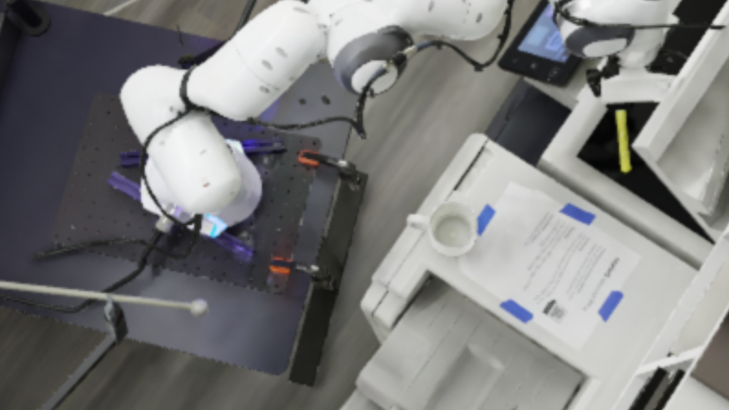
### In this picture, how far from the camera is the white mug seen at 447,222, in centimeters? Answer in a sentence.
I'd estimate 199 cm.

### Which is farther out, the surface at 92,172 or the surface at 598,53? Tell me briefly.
Looks like the surface at 92,172.

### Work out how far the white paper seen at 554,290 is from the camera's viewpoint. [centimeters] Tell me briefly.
Roughly 197 cm.

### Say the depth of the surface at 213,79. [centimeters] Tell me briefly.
156 cm, roughly.

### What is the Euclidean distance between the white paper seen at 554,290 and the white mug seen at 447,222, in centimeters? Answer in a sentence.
It's about 23 cm.

